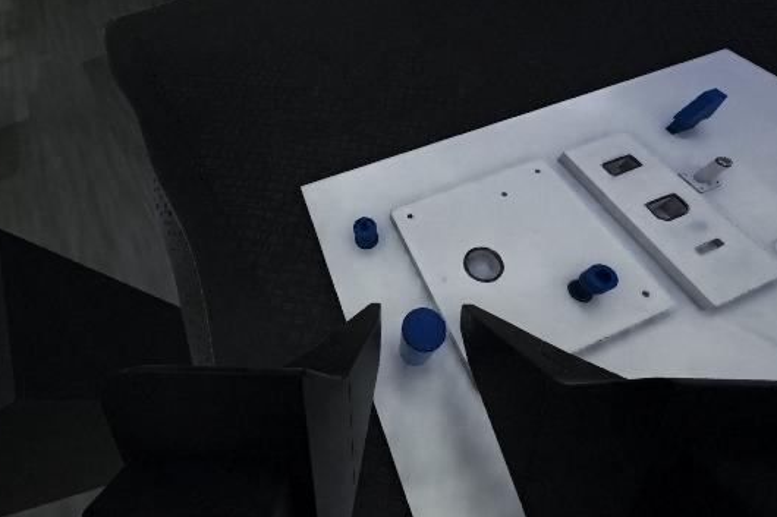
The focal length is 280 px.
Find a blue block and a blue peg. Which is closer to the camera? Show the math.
Blue block: at (697, 106), depth ≈ 18.7 cm
Blue peg: at (418, 344), depth ≈ 9.9 cm
Comparison: 9.9 < 18.7
Closer: blue peg
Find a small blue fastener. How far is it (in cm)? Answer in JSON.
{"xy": [588, 280], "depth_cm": 13.1}
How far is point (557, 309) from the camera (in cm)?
14.2
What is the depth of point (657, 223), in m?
0.162
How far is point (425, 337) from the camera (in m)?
0.100
